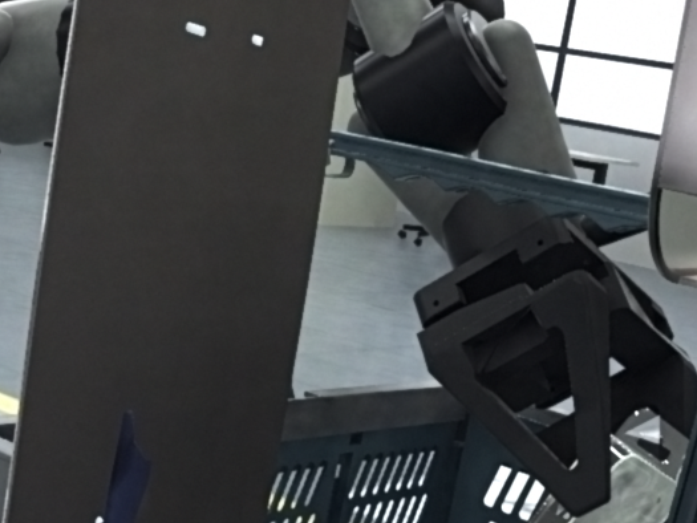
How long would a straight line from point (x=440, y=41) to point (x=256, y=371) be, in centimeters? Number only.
36.9
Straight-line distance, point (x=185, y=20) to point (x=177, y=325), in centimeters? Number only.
4.8
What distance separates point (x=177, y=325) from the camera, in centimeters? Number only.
25.0
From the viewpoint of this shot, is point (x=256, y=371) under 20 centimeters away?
No.
